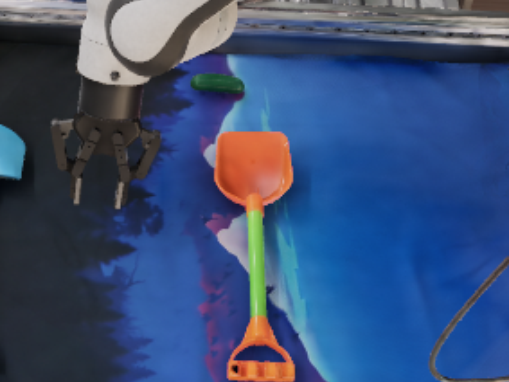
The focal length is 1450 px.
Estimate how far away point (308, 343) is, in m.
1.750
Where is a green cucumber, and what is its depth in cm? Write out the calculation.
Location: (216, 81)
Edges: (191, 80), (244, 85)
Size in pixels = √((244 − 191)² + (85 − 80)²) = 53 px
Real size ≈ 7.5 cm
Distance = focal length × real size ÷ size in pixels = 1450 × 7.5 ÷ 53 = 205.2 cm
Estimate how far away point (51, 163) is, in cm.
194.7
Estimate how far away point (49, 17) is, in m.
2.074
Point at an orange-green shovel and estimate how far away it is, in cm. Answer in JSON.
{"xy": [263, 177], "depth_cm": 191.8}
